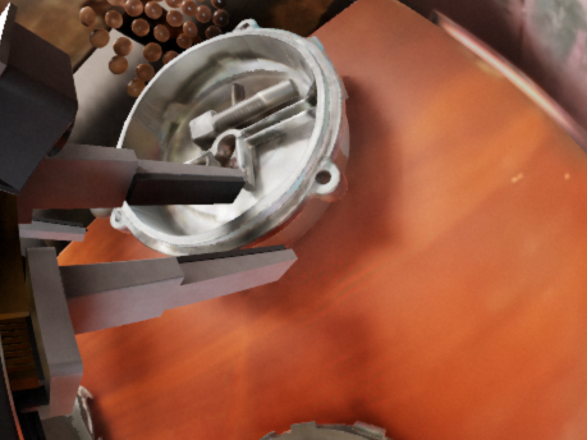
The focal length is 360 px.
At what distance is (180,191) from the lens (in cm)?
12.1

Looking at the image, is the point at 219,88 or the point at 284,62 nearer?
the point at 284,62

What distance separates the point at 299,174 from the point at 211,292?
5.4cm

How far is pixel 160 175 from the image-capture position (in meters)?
0.11

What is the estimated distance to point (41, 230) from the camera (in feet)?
0.55

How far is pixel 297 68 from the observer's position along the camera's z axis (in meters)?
0.18

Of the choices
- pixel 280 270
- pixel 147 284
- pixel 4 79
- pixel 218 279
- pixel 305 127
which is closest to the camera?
pixel 4 79

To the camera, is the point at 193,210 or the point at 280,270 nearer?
the point at 280,270

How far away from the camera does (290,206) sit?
134 mm

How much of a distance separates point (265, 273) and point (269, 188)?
2.47 inches

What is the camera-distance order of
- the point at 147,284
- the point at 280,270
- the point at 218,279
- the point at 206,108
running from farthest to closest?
1. the point at 206,108
2. the point at 280,270
3. the point at 218,279
4. the point at 147,284

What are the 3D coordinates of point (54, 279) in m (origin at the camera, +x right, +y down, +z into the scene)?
(-0.044, 0.012, 0.057)

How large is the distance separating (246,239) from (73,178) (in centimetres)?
6.6

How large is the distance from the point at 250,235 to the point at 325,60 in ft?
0.27

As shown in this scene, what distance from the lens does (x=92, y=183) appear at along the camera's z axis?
10.0 cm

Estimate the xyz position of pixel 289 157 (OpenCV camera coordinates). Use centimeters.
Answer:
(-0.2, -2.9, 17.1)

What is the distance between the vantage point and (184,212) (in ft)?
0.60

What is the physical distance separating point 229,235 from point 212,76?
0.11m

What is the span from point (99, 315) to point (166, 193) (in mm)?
53

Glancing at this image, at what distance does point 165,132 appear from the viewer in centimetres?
20.2

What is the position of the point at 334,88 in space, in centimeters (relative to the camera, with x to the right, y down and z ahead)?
(1.8, -5.4, 14.3)

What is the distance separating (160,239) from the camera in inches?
5.73
